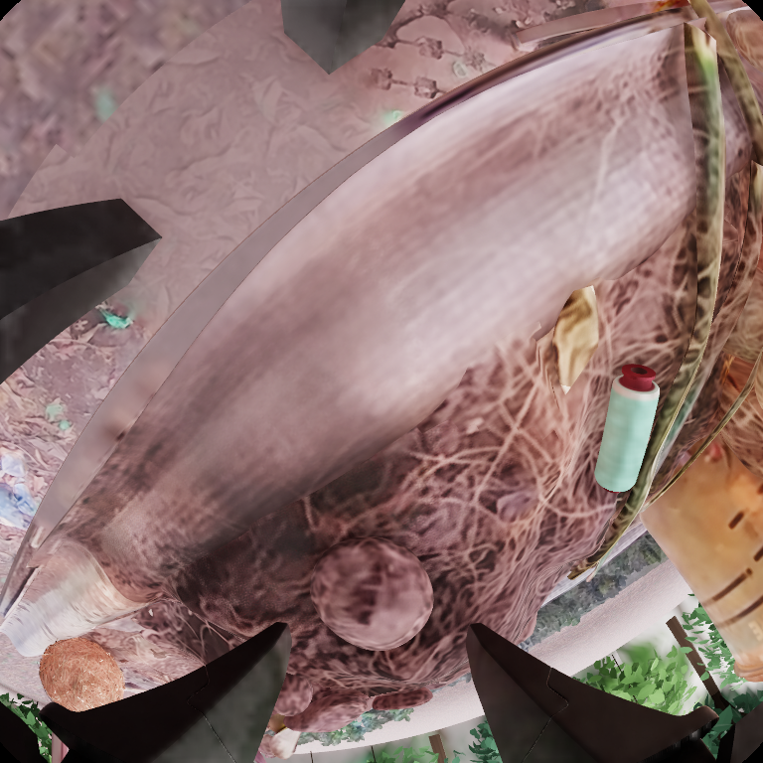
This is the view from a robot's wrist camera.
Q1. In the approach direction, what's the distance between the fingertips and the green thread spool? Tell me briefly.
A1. Looks like 2.4 centimeters.

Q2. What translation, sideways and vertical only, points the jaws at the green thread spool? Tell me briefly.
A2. I'd say 9.5 centimeters to the right and 5.8 centimeters up.

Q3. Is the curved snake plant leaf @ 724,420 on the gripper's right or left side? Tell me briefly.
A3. Looks like right.

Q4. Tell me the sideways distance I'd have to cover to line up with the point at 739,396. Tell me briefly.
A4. Roughly 17.2 centimeters to the right.

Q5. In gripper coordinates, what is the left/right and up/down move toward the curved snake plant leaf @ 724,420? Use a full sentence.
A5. Move the gripper 17.7 centimeters to the right and 5.6 centimeters up.

